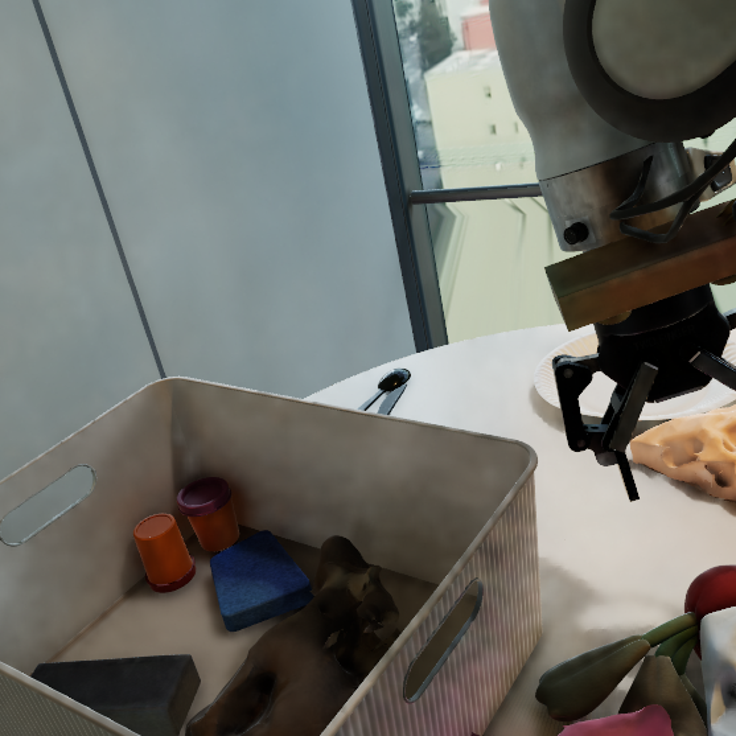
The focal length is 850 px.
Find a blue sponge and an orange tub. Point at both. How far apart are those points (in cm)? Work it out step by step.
Blue sponge: at (241, 571), depth ≈ 72.0 cm
Orange tub: at (159, 534), depth ≈ 72.0 cm
Offset across the image ≈ 7.7 cm
Depth offset = 72.0 - 72.0 = 0.0 cm
Distance = √(offset across the image² + depth offset²) = √(7.7² + 0.0²) = 7.7 cm
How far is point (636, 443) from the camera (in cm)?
79.6
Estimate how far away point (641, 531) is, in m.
0.723
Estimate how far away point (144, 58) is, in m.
1.207
